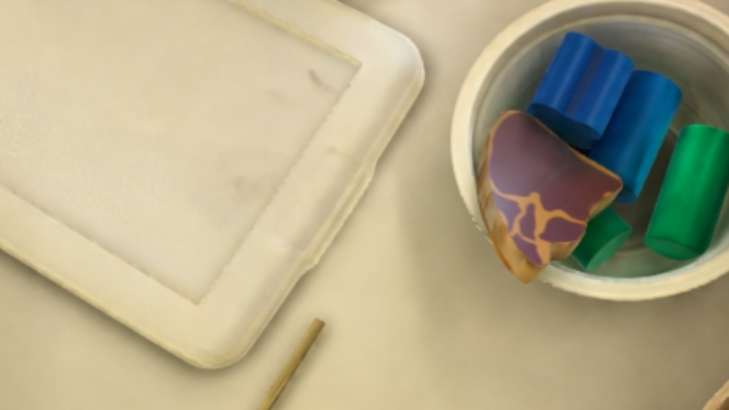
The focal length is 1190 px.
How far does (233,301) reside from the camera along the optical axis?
1.926ft

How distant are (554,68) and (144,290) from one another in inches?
9.06

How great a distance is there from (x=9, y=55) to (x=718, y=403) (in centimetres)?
42.1

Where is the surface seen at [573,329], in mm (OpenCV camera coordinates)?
(101, 60, 570)

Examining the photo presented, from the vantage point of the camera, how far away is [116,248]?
2.007ft

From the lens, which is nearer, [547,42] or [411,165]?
[547,42]

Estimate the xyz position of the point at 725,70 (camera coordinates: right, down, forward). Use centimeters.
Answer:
(17.0, -6.3, 55.8)

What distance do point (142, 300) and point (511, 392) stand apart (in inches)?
7.41

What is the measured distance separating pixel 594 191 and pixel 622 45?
0.285 feet

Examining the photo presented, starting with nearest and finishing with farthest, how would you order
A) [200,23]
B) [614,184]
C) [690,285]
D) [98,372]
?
[690,285] < [614,184] < [98,372] < [200,23]

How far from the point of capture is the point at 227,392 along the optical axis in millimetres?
584

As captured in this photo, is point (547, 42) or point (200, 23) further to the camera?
point (200, 23)

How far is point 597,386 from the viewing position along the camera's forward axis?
1.833ft

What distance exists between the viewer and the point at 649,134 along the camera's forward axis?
56.2 cm

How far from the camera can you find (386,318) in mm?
586

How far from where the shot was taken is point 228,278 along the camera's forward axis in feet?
1.941

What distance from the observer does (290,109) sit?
2.053 ft
